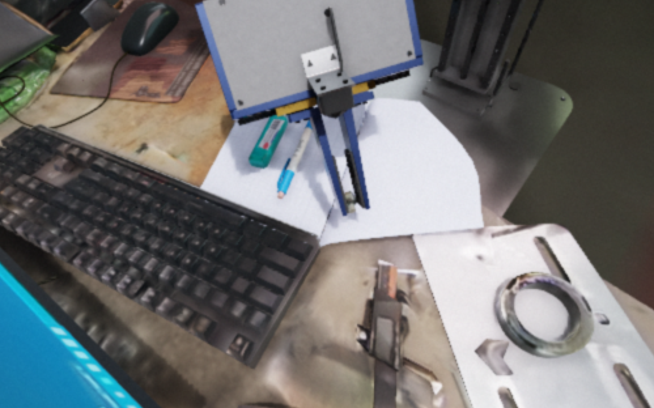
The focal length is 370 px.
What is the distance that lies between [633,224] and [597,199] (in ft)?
0.385

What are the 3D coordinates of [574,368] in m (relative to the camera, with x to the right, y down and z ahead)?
(0.194, 0.129, 0.298)

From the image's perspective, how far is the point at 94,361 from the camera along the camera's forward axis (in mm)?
207

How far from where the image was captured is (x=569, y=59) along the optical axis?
1.584 metres

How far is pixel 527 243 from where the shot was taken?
35.6 centimetres

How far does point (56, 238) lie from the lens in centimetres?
35.7

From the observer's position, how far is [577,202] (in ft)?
4.055

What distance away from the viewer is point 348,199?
33.7 cm

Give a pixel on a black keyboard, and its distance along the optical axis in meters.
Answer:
[131,245], 0.367 meters

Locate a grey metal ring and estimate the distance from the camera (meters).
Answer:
(553, 349), 0.291 meters

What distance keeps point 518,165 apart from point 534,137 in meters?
0.098

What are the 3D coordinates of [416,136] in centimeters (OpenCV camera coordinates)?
(9.6, -7.2, 41.1)

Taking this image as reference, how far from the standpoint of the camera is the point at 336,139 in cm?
43.7

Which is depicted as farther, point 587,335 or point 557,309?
point 557,309

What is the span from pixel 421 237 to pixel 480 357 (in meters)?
0.116

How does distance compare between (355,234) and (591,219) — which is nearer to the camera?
(355,234)

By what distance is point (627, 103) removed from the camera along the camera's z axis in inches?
56.56

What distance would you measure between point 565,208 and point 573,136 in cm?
31.4

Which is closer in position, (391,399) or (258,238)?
(391,399)
